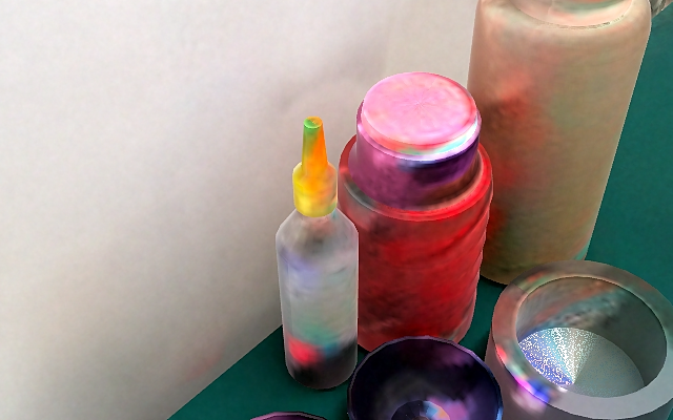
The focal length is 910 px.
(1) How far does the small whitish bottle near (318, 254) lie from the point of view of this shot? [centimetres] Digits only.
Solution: 42.1
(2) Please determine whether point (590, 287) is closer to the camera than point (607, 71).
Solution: No.
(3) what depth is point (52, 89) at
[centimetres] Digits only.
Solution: 35.5
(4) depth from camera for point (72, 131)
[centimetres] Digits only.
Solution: 37.4
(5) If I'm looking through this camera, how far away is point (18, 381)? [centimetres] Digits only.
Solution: 42.8
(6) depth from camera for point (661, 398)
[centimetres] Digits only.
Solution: 44.0
